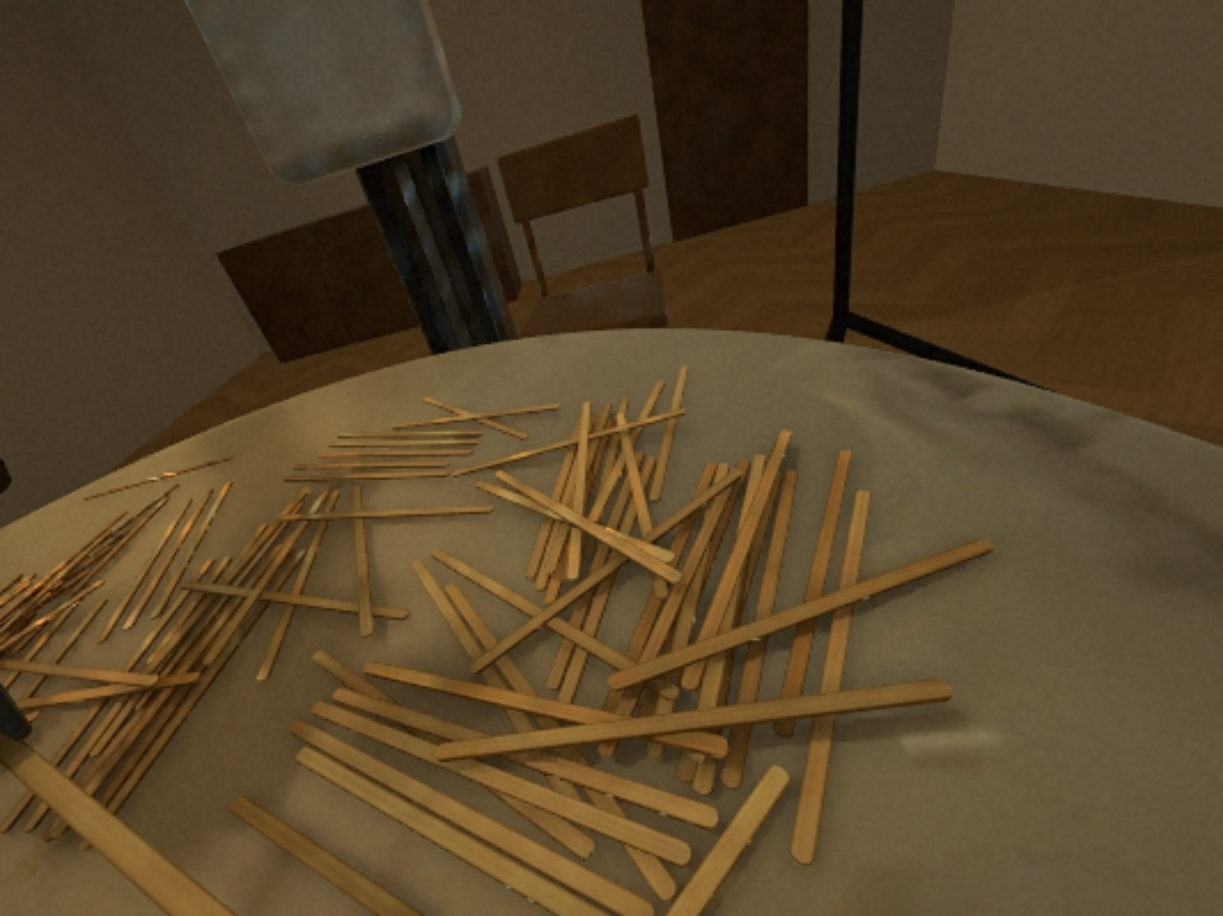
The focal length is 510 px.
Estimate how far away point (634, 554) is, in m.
0.182
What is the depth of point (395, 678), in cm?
18.3
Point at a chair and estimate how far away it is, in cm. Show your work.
Location: (595, 168)
Endpoints: (525, 236), (646, 221)
Apparent size = √((646 - 525)² + (236 - 221)²) = 122 px
Real size ≈ 33.9 cm
Depth = focal length · real size / apparent size = 510 · 33.9 / 122 = 141.7 cm
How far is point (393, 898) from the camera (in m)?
0.129
